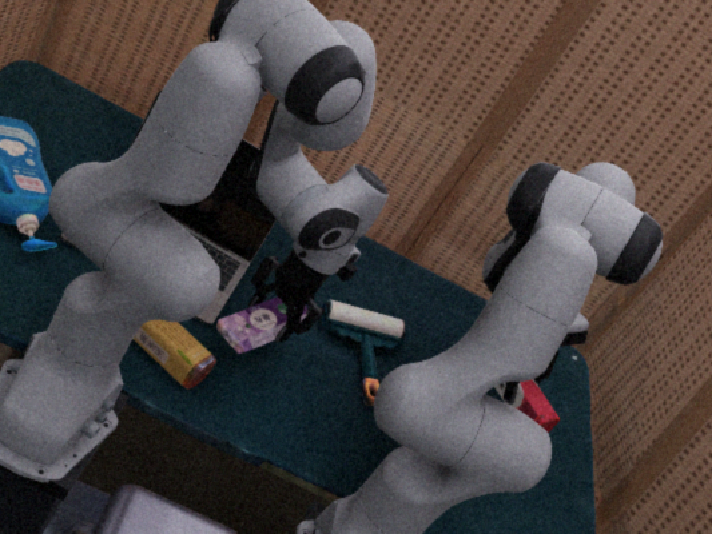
Q1. Depth reading at the purple toothpaste box at (245, 337)? Roughly is fine.
A1. 6 feet

Q2. I'm trying to tell which is farther from the camera, pixel (261, 63) or pixel (58, 299).
A2. pixel (58, 299)

Q3. How far is pixel (70, 88) from me, looking through this camera? Roughly is fine.
A3. 7 feet

Q4. Is pixel (599, 334) located more distant from the camera compared to pixel (663, 491)? Write 1 for yes and 0 for no.
A4. 1

Q5. Tell me how far into the scene pixel (400, 64) sits, measured from the camera. Roughly is fine.
A5. 8 feet

Q6. Any idea how far pixel (663, 491) is from the purple toothpaste box at (245, 337)? Roughly is fine.
A6. 3 feet

Q7. Pixel (563, 106) is how far from the camera? Roughly is fine.
A7. 7 feet

